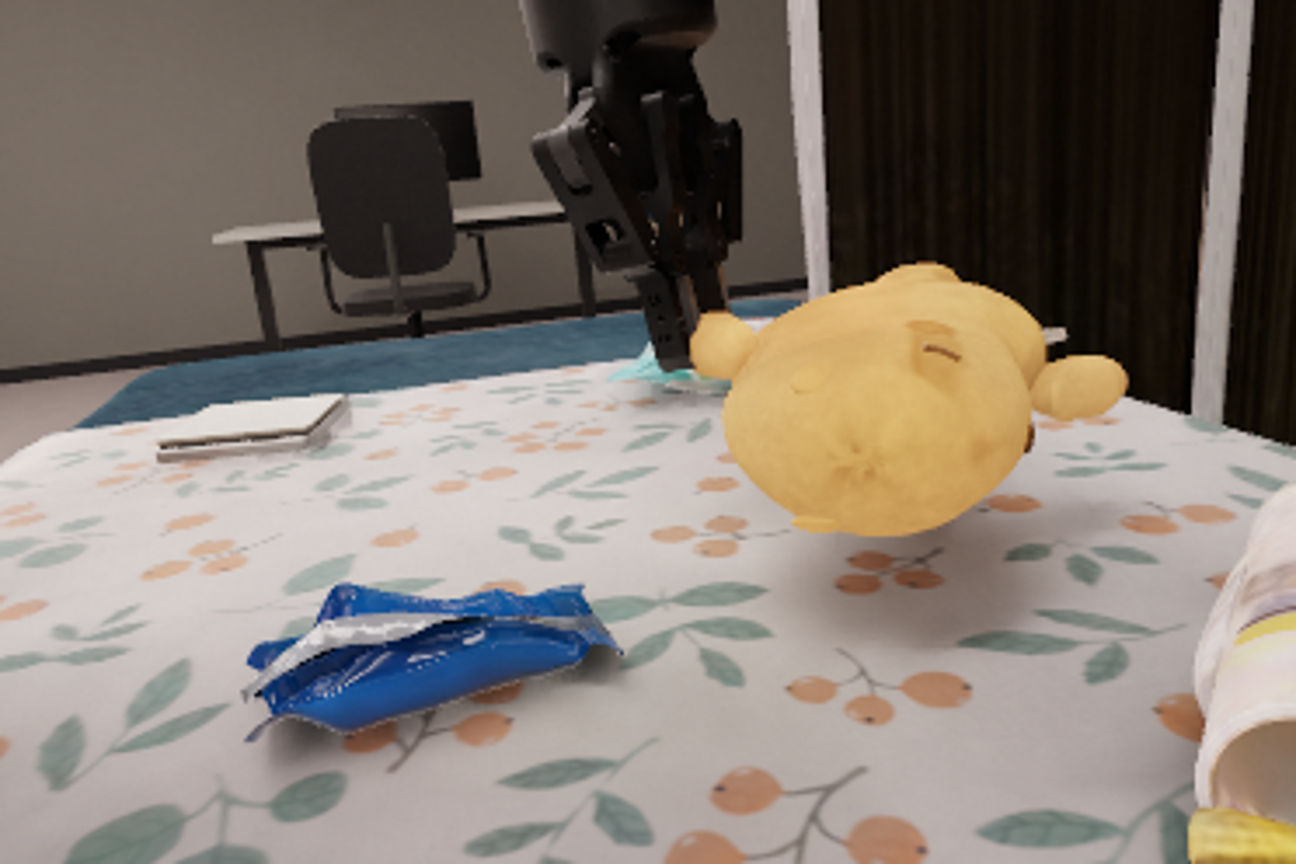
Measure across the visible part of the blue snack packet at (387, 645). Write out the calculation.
Actual span ≈ 12.2 cm
Opposite edges: (243, 687), (585, 588)
Span in the image = √((585 − 243)² + (687 − 588)²) = 356 px
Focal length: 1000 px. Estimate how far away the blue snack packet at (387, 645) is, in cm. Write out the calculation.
Depth = focal length × actual span / span in the image = 1000 × 12.2 / 356 = 34.3 cm
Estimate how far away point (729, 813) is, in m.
0.268
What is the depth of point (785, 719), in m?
0.310
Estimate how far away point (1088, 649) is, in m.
0.338
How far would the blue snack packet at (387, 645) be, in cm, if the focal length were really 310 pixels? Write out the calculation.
Depth = focal length × actual span / span in the image = 310 × 12.2 / 356 = 10.6 cm
